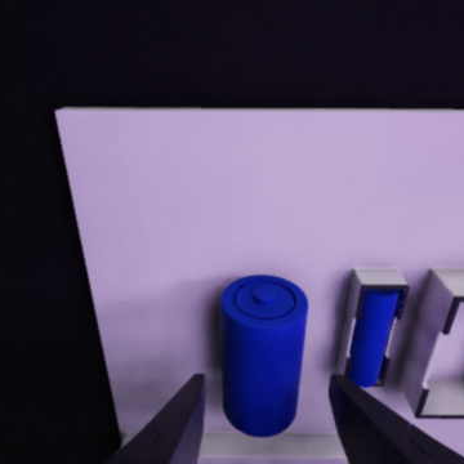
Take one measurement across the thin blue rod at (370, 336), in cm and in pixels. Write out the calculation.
Physical size: about 1.3 cm
Edges: (353, 332), (386, 340)
Apparent size = sqrt((386 - 353)^2 + (340 - 332)^2) = 34 px
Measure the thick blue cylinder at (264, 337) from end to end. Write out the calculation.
Physical size: about 6.5 cm
Edges: (264, 274), (264, 436)
Apparent size = 436 - 274 = 162 px
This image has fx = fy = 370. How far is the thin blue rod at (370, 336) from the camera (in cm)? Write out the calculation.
Distance = focal length * physical size / apparent size = 370 * 1.3 / 34 = 14.1 cm
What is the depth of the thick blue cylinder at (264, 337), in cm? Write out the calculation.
Distance = focal length * physical size / apparent size = 370 * 6.5 / 162 = 14.8 cm
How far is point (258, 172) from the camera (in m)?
0.135
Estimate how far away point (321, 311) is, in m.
0.163
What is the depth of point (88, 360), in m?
0.186
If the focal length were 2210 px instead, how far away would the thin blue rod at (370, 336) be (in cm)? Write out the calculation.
Distance = focal length * physical size / apparent size = 2210 * 1.3 / 34 = 84.5 cm
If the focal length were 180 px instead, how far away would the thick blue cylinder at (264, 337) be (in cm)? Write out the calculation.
Distance = focal length * physical size / apparent size = 180 * 6.5 / 162 = 7.2 cm
